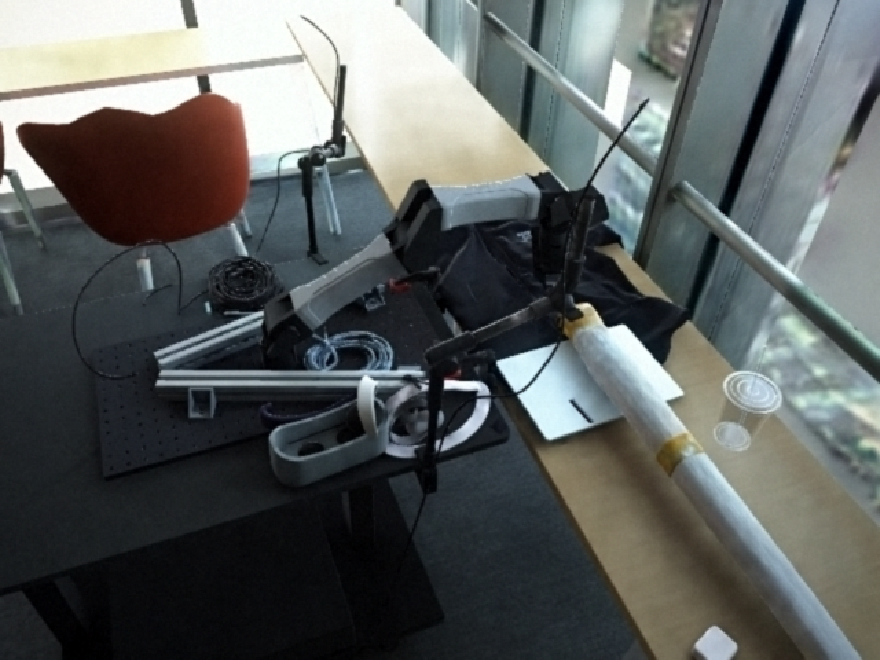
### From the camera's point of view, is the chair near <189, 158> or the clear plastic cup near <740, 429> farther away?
It would be the chair.

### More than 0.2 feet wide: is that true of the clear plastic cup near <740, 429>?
Yes.

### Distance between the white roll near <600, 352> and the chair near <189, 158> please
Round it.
It's about 5 feet.

